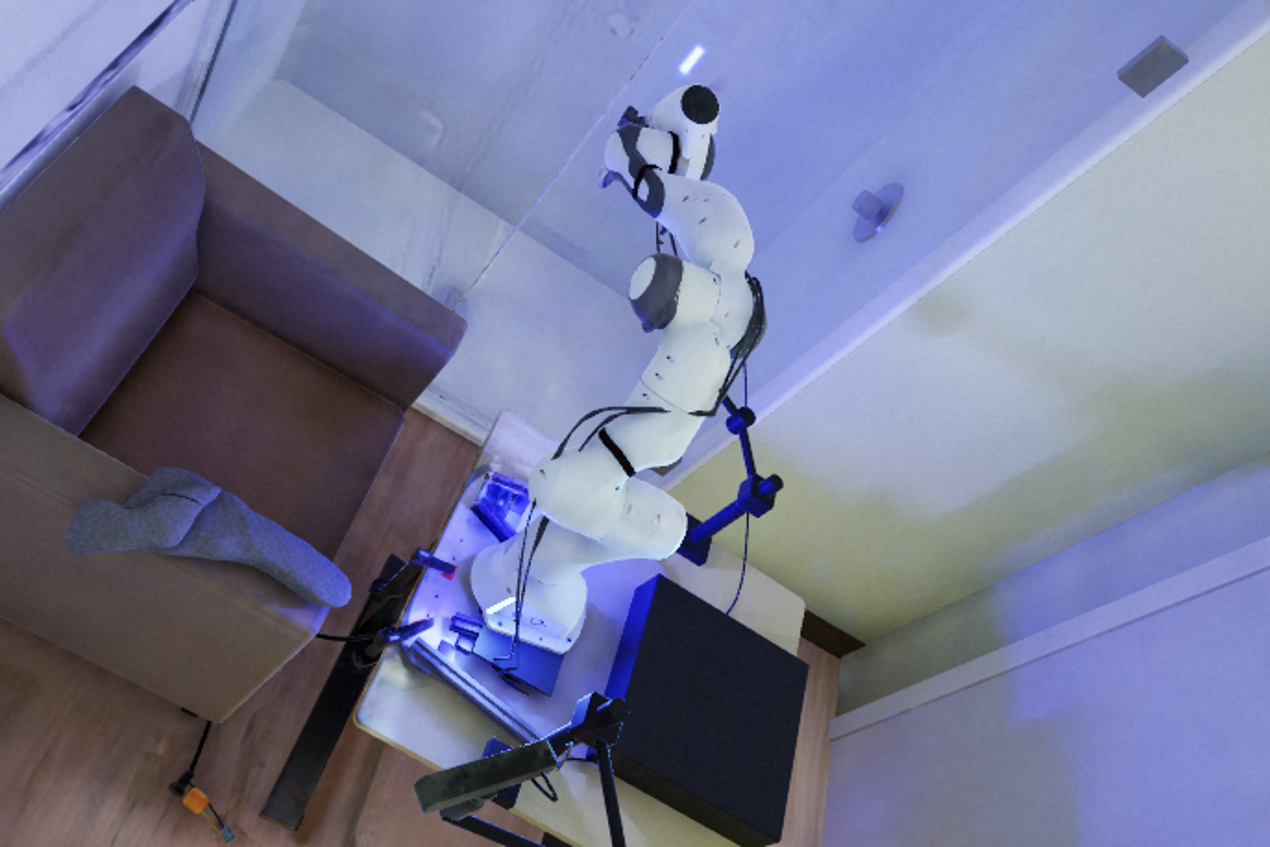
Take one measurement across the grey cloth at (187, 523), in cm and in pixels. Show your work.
Physical size ~ 36.1 cm
Endpoints: (85, 502), (317, 551)
Size in pixels = sqrt((317 - 85)**2 + (551 - 502)**2) = 237 px
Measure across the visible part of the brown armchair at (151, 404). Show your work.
Physical size ~ 94.3 cm
Endpoints: (36, 633), (262, 184)
Size in pixels = sqrt((262 - 36)**2 + (633 - 184)**2) = 503 px
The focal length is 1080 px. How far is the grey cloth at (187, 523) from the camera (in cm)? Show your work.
Depth = focal length * physical size / size in pixels = 1080 * 36.1 / 237 = 164.5 cm
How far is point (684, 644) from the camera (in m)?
1.931
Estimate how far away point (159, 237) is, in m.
1.897
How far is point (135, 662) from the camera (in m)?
2.039
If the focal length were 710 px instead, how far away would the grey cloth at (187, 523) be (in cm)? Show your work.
Depth = focal length * physical size / size in pixels = 710 * 36.1 / 237 = 108.1 cm
